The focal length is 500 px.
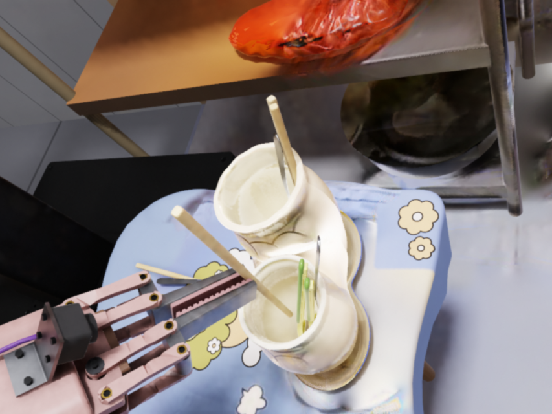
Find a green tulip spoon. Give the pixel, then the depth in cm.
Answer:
[309,291], 37.4 cm

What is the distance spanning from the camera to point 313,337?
387 millimetres

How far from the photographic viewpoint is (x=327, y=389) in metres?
0.456

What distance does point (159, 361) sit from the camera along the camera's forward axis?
0.297m

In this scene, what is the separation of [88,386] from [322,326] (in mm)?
176

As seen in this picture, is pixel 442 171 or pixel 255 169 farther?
pixel 442 171

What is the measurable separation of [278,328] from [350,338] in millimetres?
86

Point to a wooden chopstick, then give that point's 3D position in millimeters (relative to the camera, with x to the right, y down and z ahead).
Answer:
[210, 240], at (-38, 19, 288)

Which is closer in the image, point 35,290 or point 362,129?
point 35,290

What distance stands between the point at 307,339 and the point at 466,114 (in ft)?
2.114

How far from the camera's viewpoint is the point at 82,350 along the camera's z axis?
10.87 inches

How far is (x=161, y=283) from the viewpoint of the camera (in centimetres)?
62.1

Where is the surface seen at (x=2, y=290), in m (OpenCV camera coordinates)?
(-0.603, 0.185, 1.110)

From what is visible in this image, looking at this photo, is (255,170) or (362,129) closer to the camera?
(255,170)

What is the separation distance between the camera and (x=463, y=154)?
88.5 cm

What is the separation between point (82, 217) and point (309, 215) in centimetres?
83.0

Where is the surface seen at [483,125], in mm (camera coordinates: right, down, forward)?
(366, -143, 866)

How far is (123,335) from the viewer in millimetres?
333

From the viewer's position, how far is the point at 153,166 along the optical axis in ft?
3.564
